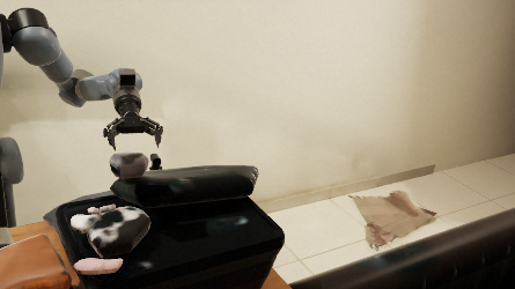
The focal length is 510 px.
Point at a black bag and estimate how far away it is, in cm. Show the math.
Pixel: (147, 195)
Edge pixels: (112, 192), (256, 179)
Size in the image = √((256 − 112)² + (192 − 179)²) = 145 px
Real size ≈ 27.6 cm
Distance from the camera = focal length × real size ÷ size in the image = 510 × 27.6 ÷ 145 = 97.1 cm
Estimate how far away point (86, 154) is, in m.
2.218
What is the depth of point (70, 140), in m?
2.153
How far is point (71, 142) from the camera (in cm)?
216.0
